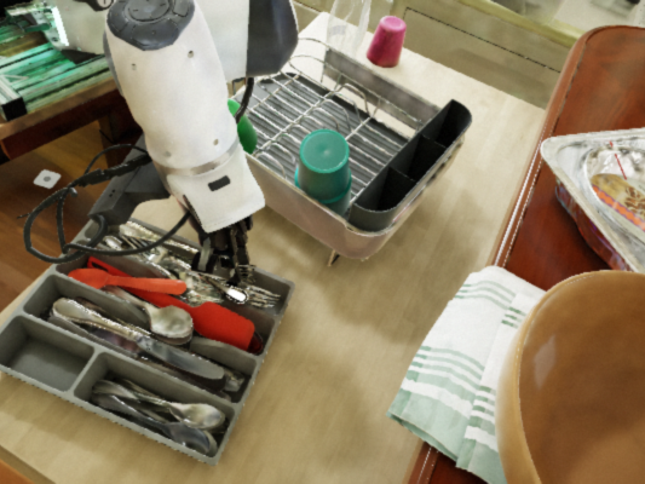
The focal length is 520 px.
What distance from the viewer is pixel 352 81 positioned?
94.9cm

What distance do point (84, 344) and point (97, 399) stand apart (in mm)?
69

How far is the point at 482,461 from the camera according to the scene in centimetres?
49.0

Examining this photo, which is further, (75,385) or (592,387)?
(75,385)

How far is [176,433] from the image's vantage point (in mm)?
605

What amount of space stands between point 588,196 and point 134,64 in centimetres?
55.4

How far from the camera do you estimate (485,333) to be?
582 mm

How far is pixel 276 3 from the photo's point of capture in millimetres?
475

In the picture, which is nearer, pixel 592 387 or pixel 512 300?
pixel 592 387

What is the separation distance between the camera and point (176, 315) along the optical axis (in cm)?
67.1

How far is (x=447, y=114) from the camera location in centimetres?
86.2

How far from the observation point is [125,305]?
25.78 inches

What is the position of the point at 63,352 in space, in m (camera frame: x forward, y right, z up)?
(0.645, -0.330, -0.141)

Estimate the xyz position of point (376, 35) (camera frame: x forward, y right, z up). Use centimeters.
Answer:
(108.6, 11.4, 43.3)

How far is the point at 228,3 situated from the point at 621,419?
56.1 cm

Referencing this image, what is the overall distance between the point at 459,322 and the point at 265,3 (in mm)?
396

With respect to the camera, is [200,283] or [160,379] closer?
[160,379]
